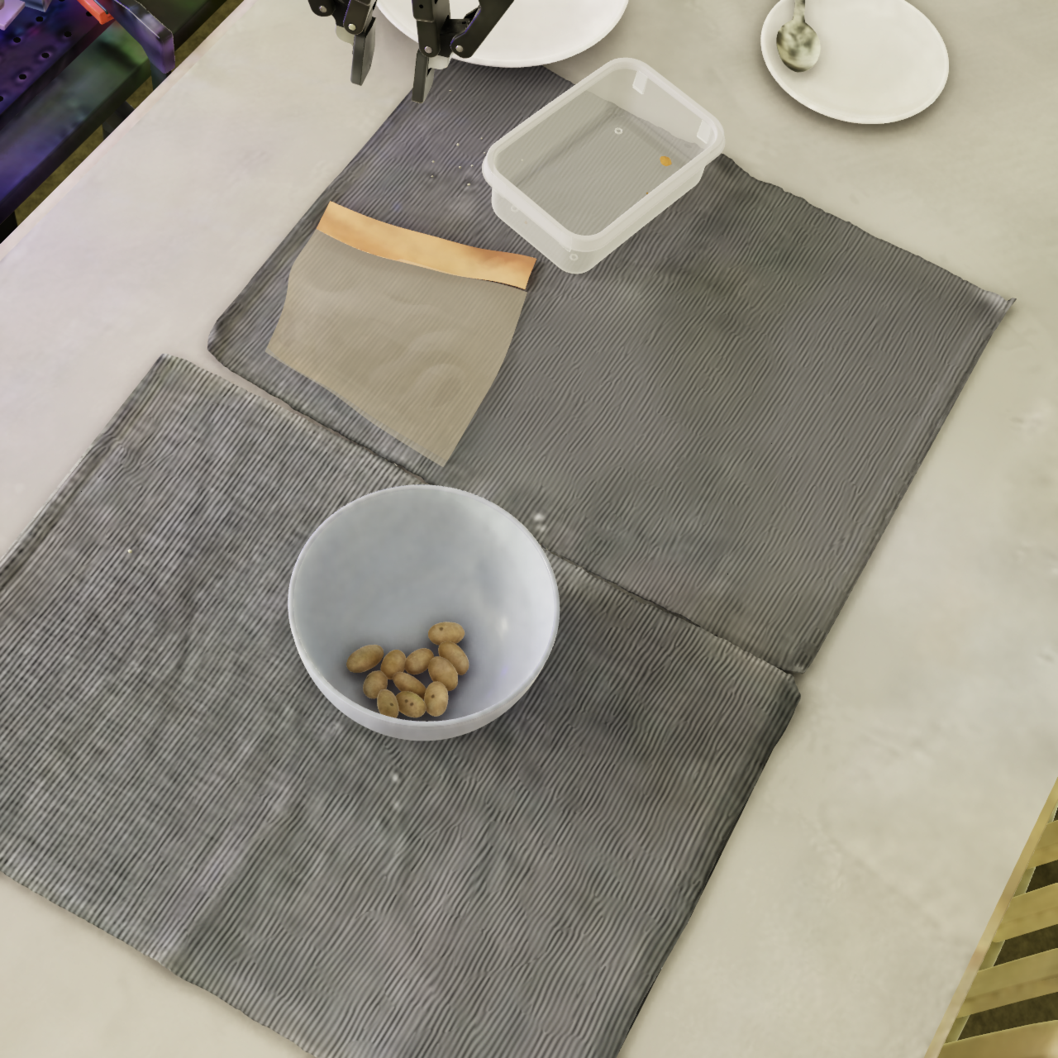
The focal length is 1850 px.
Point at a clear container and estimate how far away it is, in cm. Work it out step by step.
Position in the image: (564, 201)
Endpoints: (513, 229), (684, 92)
Size in pixels = sqrt((684 - 513)^2 + (229 - 92)^2) = 219 px
True size: about 15.4 cm
Depth = focal length * true size / size in pixels = 1850 * 15.4 / 219 = 130.1 cm
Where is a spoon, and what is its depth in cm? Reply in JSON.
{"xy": [801, 43], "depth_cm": 135.4}
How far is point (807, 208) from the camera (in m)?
1.283
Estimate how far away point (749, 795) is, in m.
1.060
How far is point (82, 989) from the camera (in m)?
0.970
